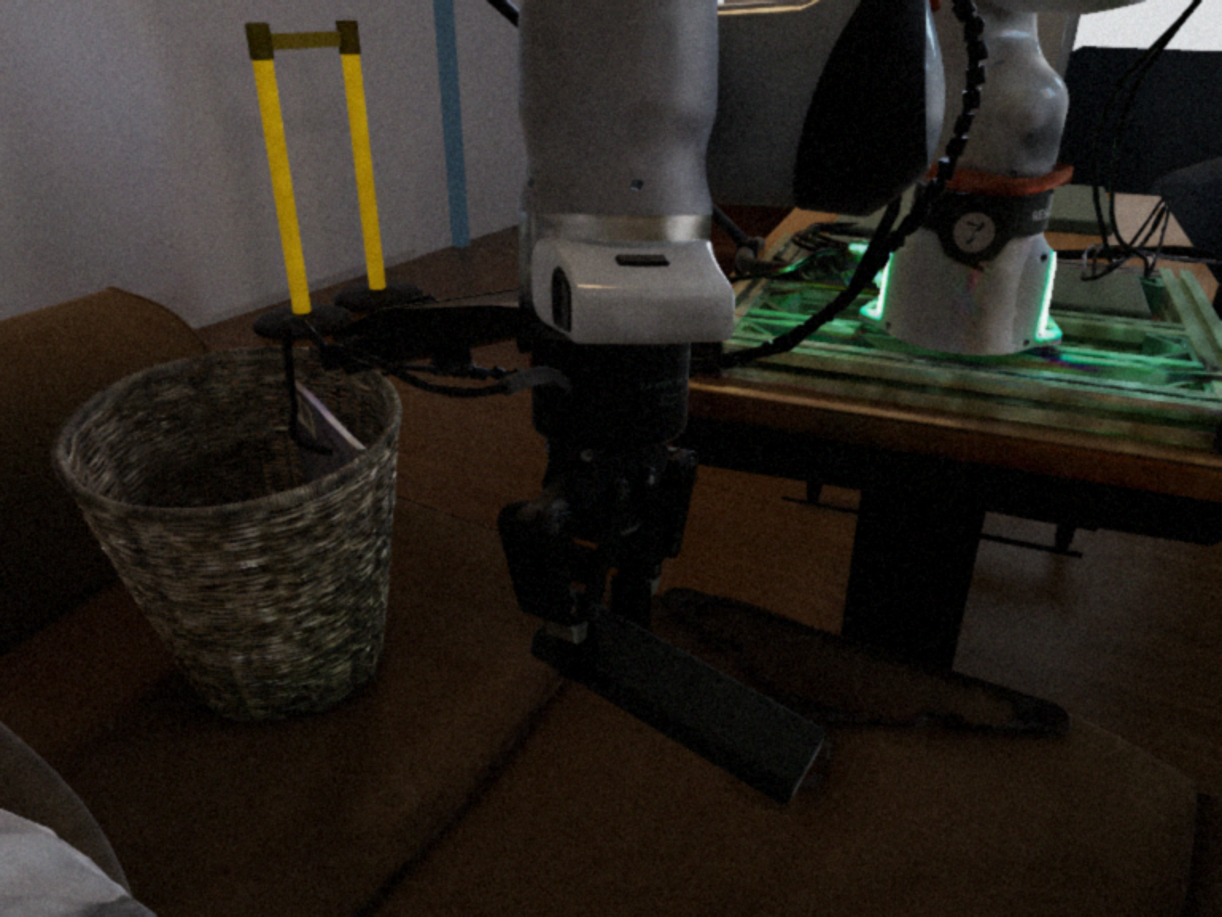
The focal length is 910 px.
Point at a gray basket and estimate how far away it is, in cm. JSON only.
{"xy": [223, 671], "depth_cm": 78.8}
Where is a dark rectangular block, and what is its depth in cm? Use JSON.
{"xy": [712, 698], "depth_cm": 44.9}
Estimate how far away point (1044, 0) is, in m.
0.70
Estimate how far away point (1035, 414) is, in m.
0.81
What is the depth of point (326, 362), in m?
0.39
